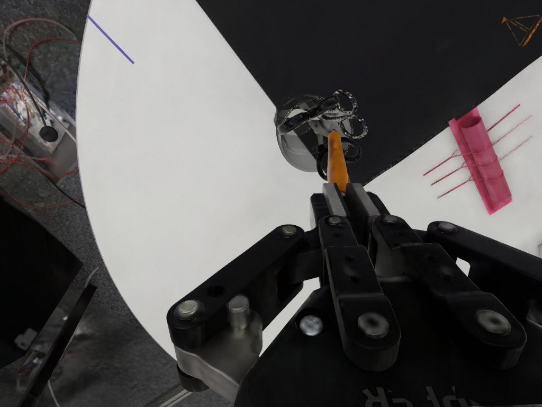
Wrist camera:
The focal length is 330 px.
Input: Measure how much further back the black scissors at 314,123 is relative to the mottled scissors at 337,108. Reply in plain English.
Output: by 0.057 m
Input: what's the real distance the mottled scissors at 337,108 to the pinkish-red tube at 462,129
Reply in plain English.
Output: That's roughly 0.259 m.
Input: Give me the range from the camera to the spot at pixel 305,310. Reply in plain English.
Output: Its depth is about 0.086 m.
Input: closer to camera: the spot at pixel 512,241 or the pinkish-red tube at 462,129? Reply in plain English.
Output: The pinkish-red tube at 462,129, by the look of it.
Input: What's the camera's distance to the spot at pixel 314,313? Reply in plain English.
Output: About 0.085 m.
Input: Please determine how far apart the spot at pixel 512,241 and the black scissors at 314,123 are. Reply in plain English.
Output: 0.474 m
